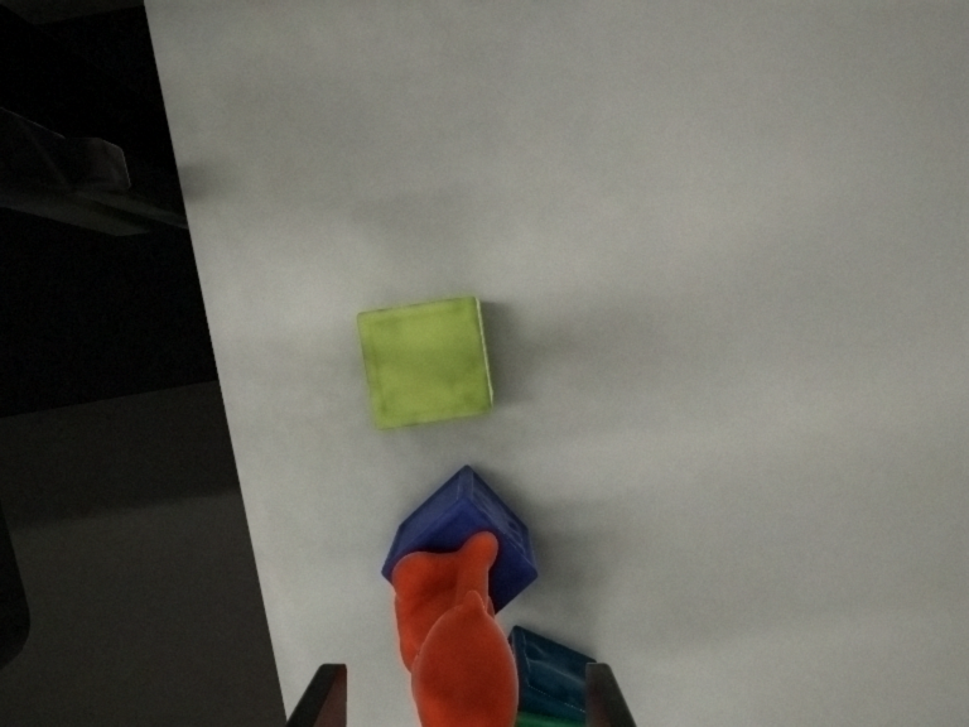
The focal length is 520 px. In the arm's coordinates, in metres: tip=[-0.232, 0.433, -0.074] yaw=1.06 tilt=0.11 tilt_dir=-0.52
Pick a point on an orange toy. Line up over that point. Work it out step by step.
Orange toy: at (477, 660)
Spot straight below the gripper: (468, 636)
Error right in the picture ≈ 0.004 m
Error up in the picture ≈ -0.005 m
Picture right, in the arm's axes = (cos(yaw), sin(yaw)) = (cos(1.06), sin(1.06)) = (0.489, 0.872)
Picture up, in the arm's axes = (-sin(yaw), cos(yaw)) = (-0.872, 0.489)
Move = error right * picture right + error up * picture up = 0.004 * (0.489, 0.872) + (-0.005) * (-0.872, 0.489) = (0.006, 0.001) m
New position = tip + move = (-0.232, 0.433) + (0.006, 0.001) = (-0.226, 0.434) m
Length of the move = sqrt(0.006^2 + 0.001^2) = 0.006 m
Lined up before moving (within 0.02 m)? 0.006 < 0.02, so yes
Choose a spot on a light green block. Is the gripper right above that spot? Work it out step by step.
Light green block: at (438, 340)
Spot straight below the gripper: (468, 636)
Error right in the picture ≈ -0.016 m
Error up in the picture ≈ 0.098 m
Picture right, in the arm's axes = (cos(yaw), sin(yaw)) = (cos(1.06), sin(1.06)) = (0.489, 0.872)
Picture up, in the arm's axes = (-sin(yaw), cos(yaw)) = (-0.872, 0.489)
Move = error right * picture right + error up * picture up = -0.016 * (0.489, 0.872) + 0.098 * (-0.872, 0.489) = (-0.093, 0.034) m
New position = tip + move = (-0.232, 0.433) + (-0.093, 0.034) = (-0.325, 0.467) m
Length of the move = sqrt((-0.093)^2 + 0.034^2) = 0.099 m
Lined up (within 0.02 m)? 0.099 >= 0.02, so no
